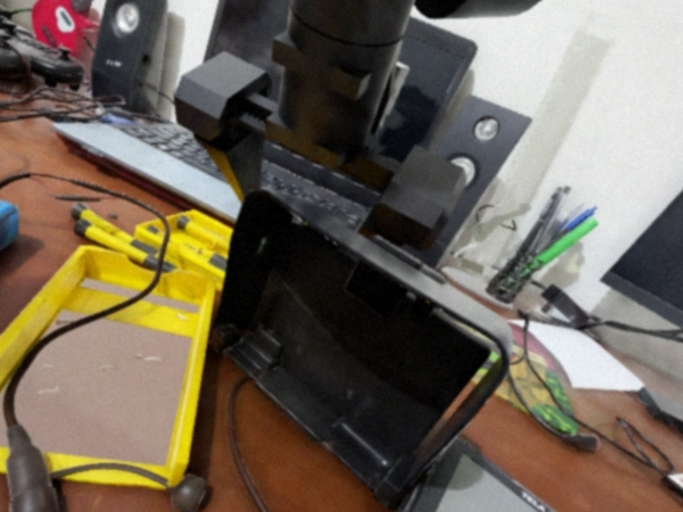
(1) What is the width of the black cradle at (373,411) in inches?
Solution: 5.4 inches
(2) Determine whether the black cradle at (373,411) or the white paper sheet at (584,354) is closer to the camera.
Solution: The black cradle
